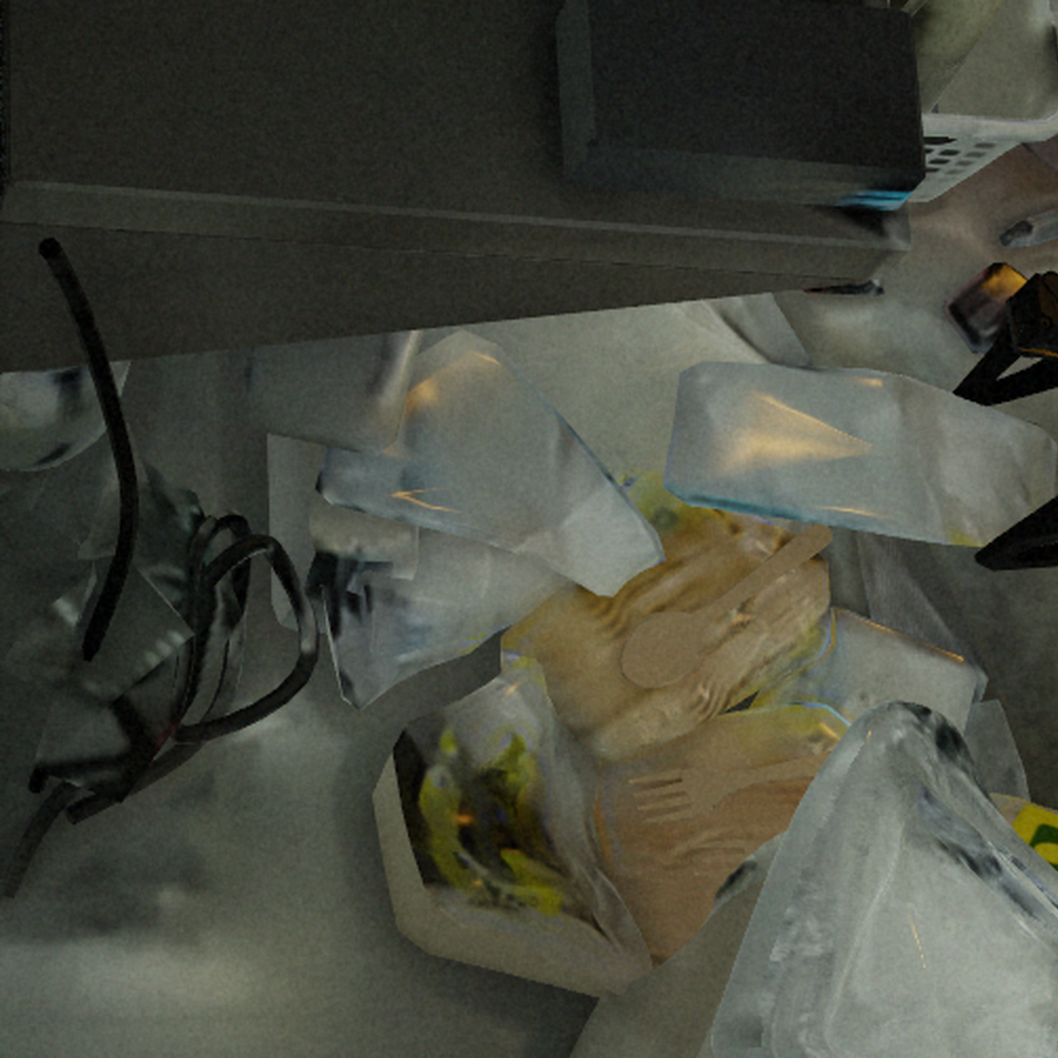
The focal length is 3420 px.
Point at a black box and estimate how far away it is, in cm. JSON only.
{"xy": [724, 66], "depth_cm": 112.7}
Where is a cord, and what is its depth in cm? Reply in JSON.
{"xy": [120, 566], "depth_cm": 126.1}
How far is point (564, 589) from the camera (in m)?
1.465
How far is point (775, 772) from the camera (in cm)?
148.4
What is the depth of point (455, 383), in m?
1.432
